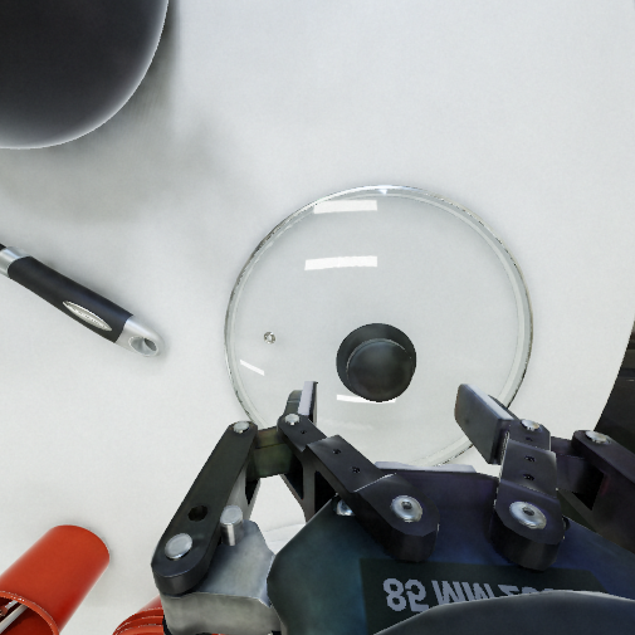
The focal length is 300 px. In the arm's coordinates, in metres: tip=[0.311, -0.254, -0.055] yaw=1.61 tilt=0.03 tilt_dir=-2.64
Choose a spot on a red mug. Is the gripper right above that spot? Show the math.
Red mug: pixel (57, 594)
Spot straight below the gripper: (374, 369)
Offset right in the picture ≈ -0.281 m
Offset up in the picture ≈ -0.234 m
Picture right, in the arm's axes = (cos(yaw), sin(yaw)) = (cos(1.61), sin(1.61)) = (-0.039, 0.999)
Picture up, in the arm's axes = (-sin(yaw), cos(yaw)) = (-0.999, -0.039)
Move = offset right × picture right + offset up × picture up = -0.281 × (-0.039, 0.999) + (-0.234) × (-0.999, -0.039) = (0.245, -0.272) m
Target = tip + move = (0.311, -0.254) + (0.245, -0.272) = (0.556, -0.526) m
Length of the move = √(0.245² + (-0.272)²) = 0.366 m
Lined up (within 0.02 m)? 0.366 ≥ 0.02, so no
